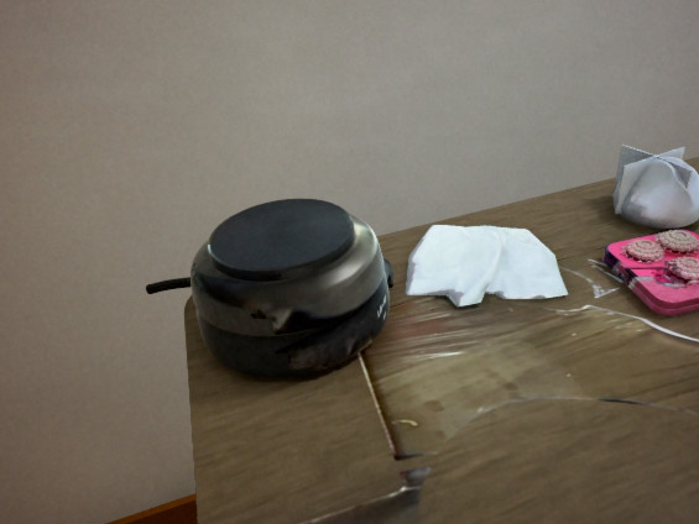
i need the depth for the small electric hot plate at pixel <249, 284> around 33.9cm
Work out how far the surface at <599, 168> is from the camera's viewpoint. around 93.8cm
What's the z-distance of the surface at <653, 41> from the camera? around 83.9cm
